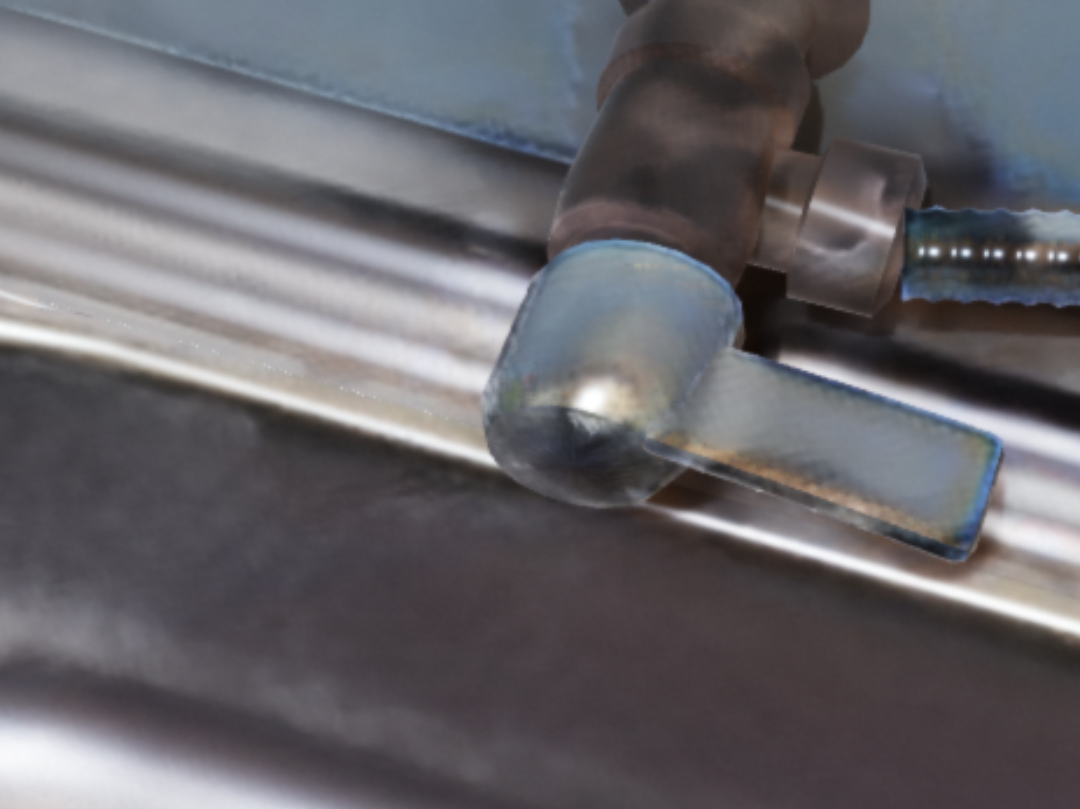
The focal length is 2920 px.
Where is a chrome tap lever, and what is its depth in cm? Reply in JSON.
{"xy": [572, 406], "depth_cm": 36.5}
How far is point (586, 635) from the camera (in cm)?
47.2
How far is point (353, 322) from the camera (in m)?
0.46
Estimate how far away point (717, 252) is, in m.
0.38
